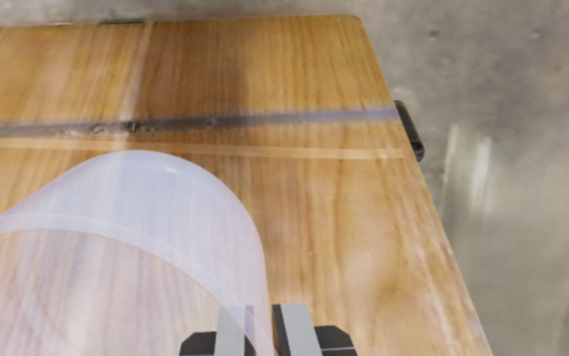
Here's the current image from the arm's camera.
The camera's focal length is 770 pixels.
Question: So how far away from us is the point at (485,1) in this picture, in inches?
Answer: About 31.5 in

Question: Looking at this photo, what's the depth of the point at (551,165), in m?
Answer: About 0.912 m

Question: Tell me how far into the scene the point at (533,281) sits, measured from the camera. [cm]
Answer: About 100.5 cm

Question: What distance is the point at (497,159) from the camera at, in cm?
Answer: About 90.4 cm

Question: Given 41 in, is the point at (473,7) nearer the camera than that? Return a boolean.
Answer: True

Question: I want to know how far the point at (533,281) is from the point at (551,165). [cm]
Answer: About 17.2 cm

